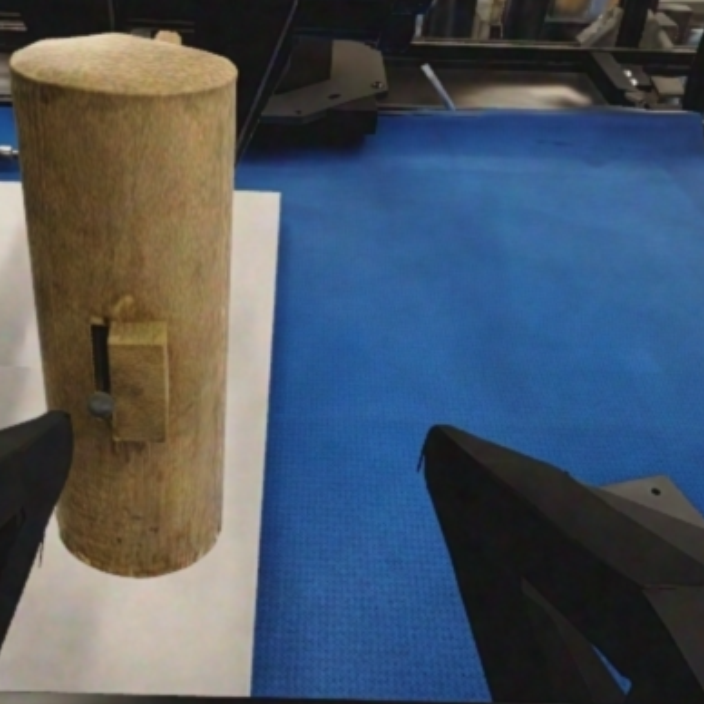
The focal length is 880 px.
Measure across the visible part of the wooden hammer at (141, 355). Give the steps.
Real span ≈ 12.2 cm
Endpoints: (121, 34), (155, 576)
Span in pixels = √((155 − 121)² + (576 − 34)²) = 543 px
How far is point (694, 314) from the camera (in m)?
0.45
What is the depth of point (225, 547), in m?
0.30
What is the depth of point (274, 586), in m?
0.30
